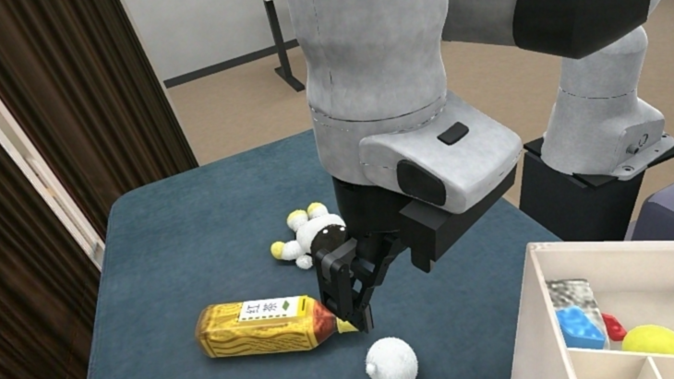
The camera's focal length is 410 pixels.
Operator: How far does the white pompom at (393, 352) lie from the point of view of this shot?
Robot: 18.0 inches
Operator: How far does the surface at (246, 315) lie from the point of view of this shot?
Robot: 20.9 inches
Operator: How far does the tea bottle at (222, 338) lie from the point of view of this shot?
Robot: 20.5 inches
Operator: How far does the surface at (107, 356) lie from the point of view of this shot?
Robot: 23.3 inches
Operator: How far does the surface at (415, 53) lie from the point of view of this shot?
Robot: 8.3 inches
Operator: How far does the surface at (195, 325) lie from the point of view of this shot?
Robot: 24.0 inches
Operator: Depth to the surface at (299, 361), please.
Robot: 20.8 inches
